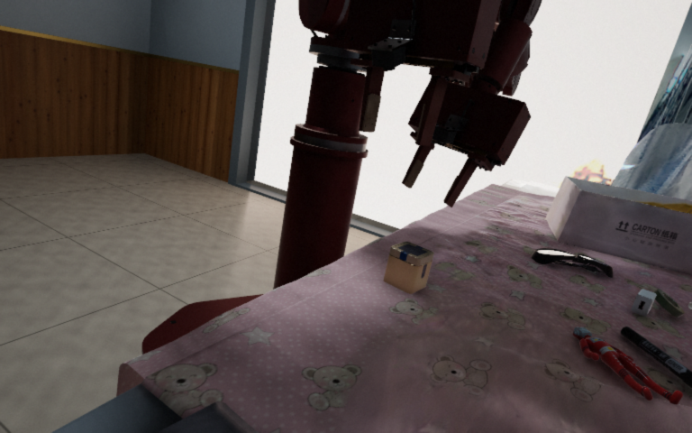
| sensor-to-black marker pen at <669, 364> distance | 18.6 inches |
| sensor-to-black glasses at <546, 256> distance | 30.7 inches |
| sensor-to-green tape roll at <660, 299> distance | 25.5 inches |
| sensor-to-surface at <614, 401> distance | 15.8 inches |
| sensor-to-white cardboard box at <632, 225> distance | 35.8 inches |
| sensor-to-square tin at <409, 279> distance | 21.8 inches |
